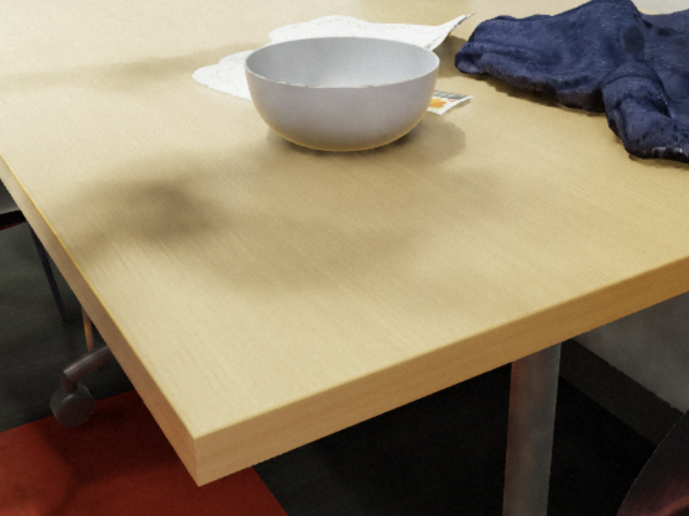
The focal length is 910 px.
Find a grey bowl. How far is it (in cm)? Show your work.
Location: (313, 94)
Endpoints: (249, 93), (434, 93)
Size in the image = 434 - 249 = 185 px
Physical size ≈ 15.5 cm
Distance = focal length × physical size / size in the image = 910 × 15.5 / 185 = 76.2 cm
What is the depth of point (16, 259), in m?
2.168
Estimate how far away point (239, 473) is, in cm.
148.6
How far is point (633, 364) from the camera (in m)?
1.582
